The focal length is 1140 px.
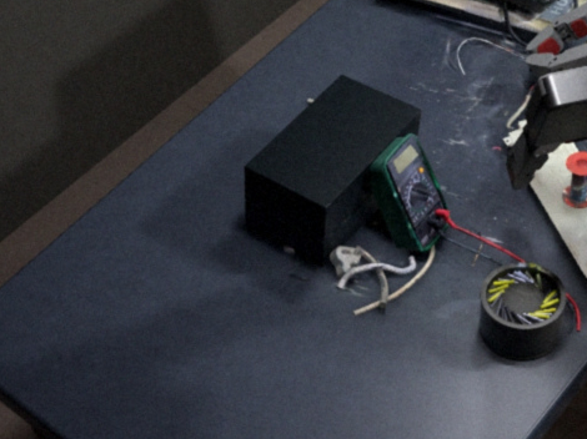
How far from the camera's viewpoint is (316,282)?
155.0 centimetres

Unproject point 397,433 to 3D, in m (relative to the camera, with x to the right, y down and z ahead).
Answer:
(0.127, 0.260, 1.379)

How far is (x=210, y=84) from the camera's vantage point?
3.168m

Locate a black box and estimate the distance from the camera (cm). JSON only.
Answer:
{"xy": [312, 164], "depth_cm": 151.9}

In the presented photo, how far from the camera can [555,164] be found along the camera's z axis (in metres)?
1.624

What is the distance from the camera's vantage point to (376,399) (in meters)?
1.415

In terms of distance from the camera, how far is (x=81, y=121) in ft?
9.469

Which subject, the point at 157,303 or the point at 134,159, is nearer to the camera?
the point at 157,303

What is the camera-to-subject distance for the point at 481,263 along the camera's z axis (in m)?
1.542

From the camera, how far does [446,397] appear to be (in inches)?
55.37

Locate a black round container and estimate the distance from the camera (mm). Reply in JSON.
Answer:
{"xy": [530, 321], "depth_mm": 1398}

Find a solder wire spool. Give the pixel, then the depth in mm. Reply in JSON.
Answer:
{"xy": [583, 165], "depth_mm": 1530}

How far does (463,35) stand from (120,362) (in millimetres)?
794

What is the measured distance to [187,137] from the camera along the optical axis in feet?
5.806

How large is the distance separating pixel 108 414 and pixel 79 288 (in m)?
0.219

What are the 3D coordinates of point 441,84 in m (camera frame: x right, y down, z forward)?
(0.233, -0.213, 1.792)

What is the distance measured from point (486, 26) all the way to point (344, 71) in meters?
0.250

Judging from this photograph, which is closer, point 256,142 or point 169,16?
point 256,142

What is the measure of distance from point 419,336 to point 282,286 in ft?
0.667
